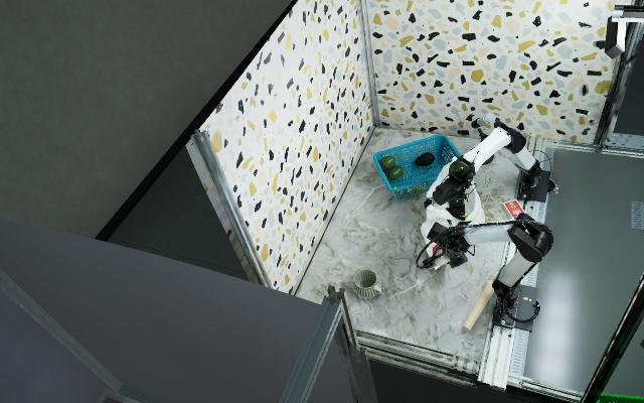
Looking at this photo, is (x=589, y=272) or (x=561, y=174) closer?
(x=589, y=272)

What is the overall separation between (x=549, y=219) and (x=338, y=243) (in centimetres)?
85.7

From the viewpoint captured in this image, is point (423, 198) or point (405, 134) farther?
point (405, 134)

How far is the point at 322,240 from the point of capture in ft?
7.124

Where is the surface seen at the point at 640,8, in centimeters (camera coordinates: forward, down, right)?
(124.8, -47.2, 78.0)

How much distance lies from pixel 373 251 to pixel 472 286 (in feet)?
1.345

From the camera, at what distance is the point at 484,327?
1778 mm

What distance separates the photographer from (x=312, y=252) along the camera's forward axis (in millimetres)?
2148

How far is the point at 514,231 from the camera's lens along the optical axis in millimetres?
1490

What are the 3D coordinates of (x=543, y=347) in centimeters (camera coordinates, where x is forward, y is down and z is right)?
(169.8, 48.4, 73.9)

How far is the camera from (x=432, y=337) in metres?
1.787

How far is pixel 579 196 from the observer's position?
2.098 metres

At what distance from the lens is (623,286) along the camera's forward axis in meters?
1.797

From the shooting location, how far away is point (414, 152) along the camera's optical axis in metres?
2.353

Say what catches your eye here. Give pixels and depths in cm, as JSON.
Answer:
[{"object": "round fluted ceramic cup", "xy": [364, 283], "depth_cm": 197.6}, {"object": "turquoise plastic basket", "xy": [418, 177], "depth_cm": 231.2}]

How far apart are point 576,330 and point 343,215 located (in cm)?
100.0

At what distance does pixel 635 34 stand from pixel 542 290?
99.7 centimetres

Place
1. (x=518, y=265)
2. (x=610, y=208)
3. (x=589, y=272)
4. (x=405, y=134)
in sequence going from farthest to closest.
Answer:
(x=405, y=134) > (x=610, y=208) > (x=589, y=272) > (x=518, y=265)
